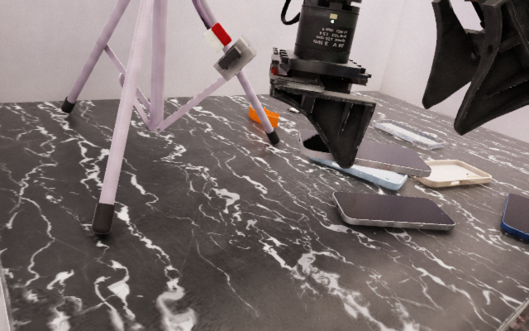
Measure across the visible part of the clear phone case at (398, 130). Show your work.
Real span ≈ 15.8 cm
Edge pixels: (373, 120), (440, 147)
Span in the image = √((440 - 373)² + (147 - 120)²) = 72 px
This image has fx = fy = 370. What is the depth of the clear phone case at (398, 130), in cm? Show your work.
Distance from the camera = focal length × real span / span in the image = 370 × 15.8 / 72 = 81.2 cm
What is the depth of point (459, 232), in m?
0.469
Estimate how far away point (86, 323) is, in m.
0.264
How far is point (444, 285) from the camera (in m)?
0.368
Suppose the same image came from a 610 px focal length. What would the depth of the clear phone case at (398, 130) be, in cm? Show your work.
Distance from the camera = focal length × real span / span in the image = 610 × 15.8 / 72 = 133.9 cm
